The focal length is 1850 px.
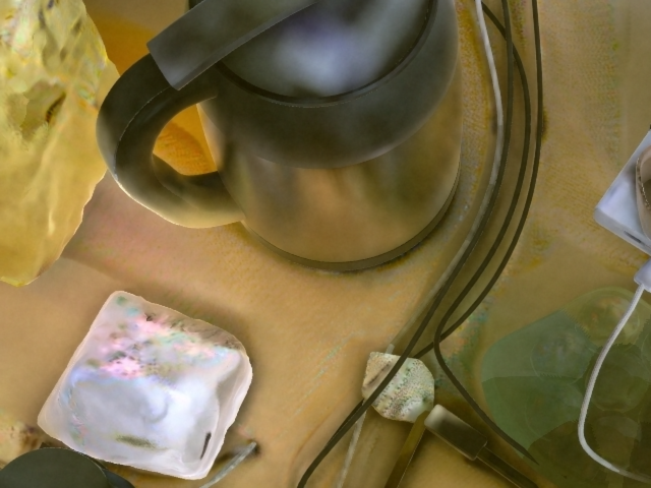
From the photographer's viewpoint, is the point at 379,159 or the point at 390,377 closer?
the point at 379,159

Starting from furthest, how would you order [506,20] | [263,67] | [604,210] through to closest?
[506,20] > [604,210] > [263,67]

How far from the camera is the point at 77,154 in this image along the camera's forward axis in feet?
3.694

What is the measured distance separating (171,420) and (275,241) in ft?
0.428

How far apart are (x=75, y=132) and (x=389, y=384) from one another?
0.243 m

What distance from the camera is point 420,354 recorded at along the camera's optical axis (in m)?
1.127

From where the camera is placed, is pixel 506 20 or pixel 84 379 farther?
pixel 506 20

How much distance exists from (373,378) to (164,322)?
0.429 ft

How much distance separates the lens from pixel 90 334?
110.3 cm

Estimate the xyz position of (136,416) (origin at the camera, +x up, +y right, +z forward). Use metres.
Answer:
(-0.100, -0.109, 1.071)

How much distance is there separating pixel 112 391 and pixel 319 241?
0.496ft

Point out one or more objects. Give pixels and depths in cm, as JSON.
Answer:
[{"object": "long black cord", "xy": [391, 375], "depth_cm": 111.5}, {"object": "electric kettle", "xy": [340, 115], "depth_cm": 95.0}, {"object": "white tissue pack", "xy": [190, 369], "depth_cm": 109.0}, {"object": "greyish-white cord", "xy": [400, 334], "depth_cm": 113.3}]

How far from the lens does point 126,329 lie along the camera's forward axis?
1104 millimetres

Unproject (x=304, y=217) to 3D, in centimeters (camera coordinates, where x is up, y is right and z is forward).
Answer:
(1.5, -1.2, 106.1)

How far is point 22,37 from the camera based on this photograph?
1.075m

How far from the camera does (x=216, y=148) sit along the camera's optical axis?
1050 millimetres

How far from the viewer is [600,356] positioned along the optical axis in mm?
1028

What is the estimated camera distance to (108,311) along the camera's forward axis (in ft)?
3.662
